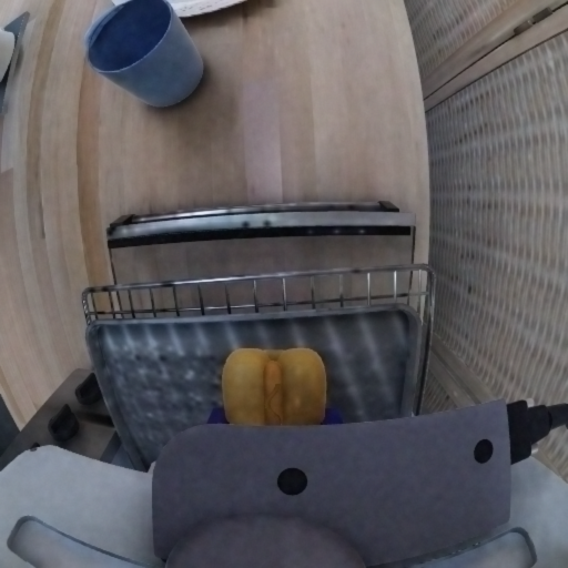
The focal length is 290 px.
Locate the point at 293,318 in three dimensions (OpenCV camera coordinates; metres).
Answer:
(0.006, 0.023, 0.190)

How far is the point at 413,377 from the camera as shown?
7.28 inches

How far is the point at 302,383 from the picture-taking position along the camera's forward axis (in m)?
0.121

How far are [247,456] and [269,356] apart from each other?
8.2cm

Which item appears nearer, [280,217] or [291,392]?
[291,392]

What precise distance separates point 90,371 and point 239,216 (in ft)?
0.914

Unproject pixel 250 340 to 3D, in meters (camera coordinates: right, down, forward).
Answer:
(-0.023, 0.039, 0.193)

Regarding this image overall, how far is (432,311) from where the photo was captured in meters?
0.187

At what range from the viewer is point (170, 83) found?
7.65 inches

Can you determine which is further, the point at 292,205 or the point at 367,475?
the point at 292,205

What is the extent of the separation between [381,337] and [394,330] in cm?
1.1

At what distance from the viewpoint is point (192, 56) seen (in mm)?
189

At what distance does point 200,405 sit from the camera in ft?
0.676

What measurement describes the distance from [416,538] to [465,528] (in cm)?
1.3

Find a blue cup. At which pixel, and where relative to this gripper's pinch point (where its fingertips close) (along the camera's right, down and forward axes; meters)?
(128, 44), offset (-0.146, -0.306, 0.033)

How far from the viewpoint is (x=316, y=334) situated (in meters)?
0.192

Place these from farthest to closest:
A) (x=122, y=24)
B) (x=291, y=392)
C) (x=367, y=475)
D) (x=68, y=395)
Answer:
(x=68, y=395) → (x=122, y=24) → (x=291, y=392) → (x=367, y=475)

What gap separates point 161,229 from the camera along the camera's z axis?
237 millimetres
